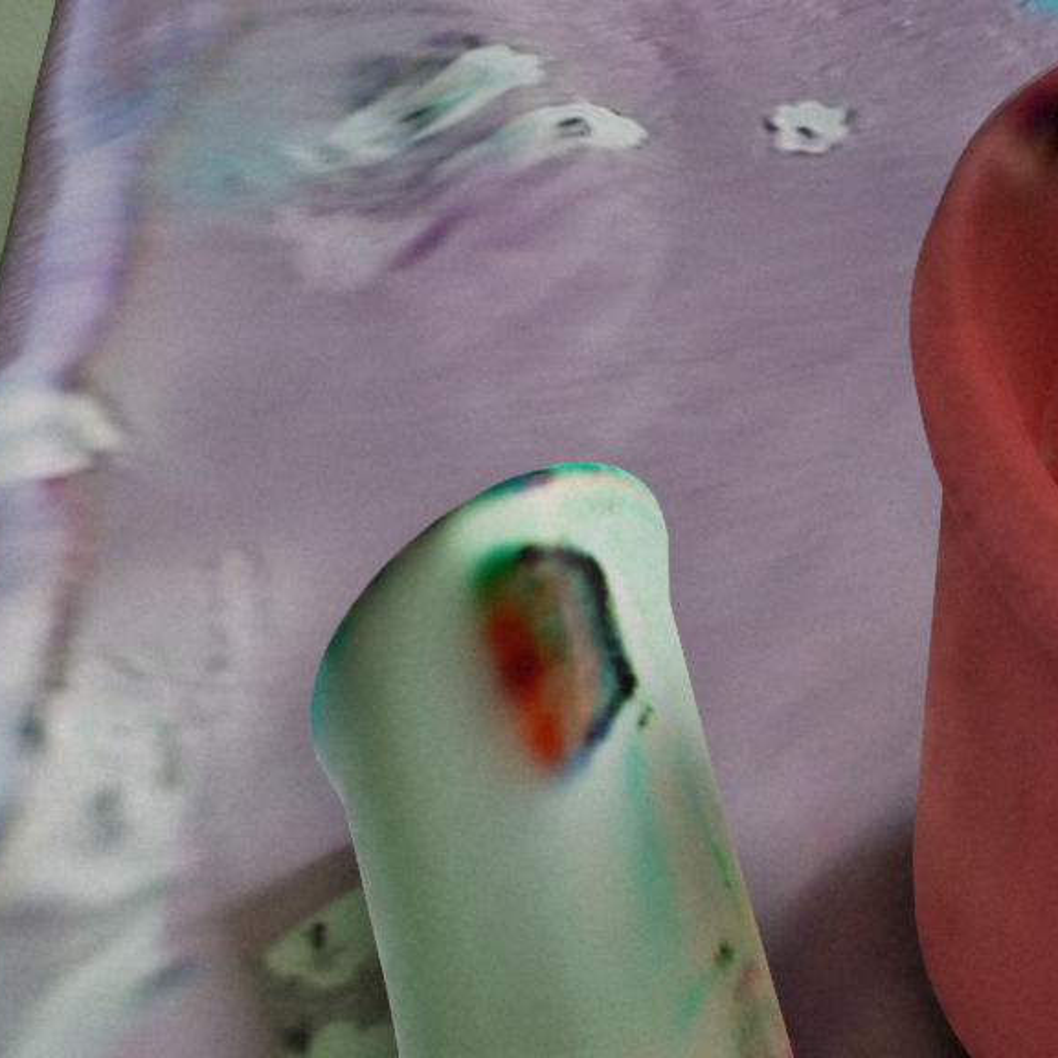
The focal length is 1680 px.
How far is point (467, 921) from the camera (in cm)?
17.5
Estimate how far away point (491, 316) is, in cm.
31.9
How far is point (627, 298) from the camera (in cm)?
32.2
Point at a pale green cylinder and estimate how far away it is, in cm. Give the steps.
Pixel: (511, 735)
Endpoints: (352, 838), (709, 752)
Apparent size = √((709 - 352)² + (838 - 752)²) = 367 px
True size ≈ 4.3 cm
Distance from the camera = focal length × true size / apparent size = 1680 × 4.3 / 367 = 19.7 cm
